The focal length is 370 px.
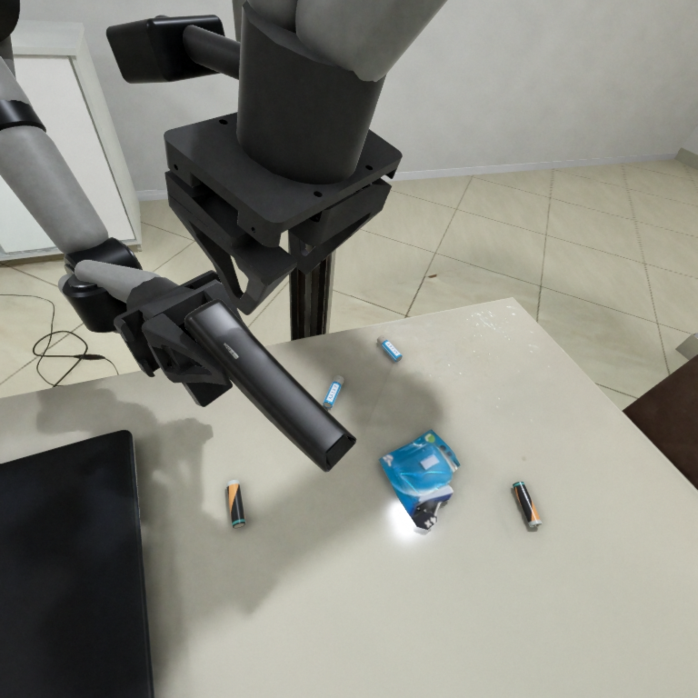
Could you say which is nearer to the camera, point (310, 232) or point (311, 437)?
point (310, 232)

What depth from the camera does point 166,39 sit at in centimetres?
16.8

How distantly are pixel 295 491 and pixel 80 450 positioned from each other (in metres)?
0.241

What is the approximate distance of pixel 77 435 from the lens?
0.453 meters

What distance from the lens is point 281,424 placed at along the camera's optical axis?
0.278m

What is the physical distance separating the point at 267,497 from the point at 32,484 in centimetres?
23.8

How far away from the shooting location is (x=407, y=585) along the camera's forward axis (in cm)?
38.2

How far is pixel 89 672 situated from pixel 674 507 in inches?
25.08

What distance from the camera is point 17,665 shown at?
295 millimetres

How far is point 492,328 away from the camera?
0.655m

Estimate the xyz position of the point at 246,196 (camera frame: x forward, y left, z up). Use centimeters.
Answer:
(14.7, 4.0, 6.0)

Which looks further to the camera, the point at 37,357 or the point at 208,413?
the point at 37,357

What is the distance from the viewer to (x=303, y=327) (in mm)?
1042

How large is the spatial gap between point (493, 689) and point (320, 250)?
408mm

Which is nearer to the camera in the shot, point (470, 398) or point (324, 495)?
point (324, 495)

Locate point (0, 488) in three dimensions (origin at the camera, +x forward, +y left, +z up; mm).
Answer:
(379, 352, -141)

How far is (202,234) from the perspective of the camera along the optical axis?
0.630 ft
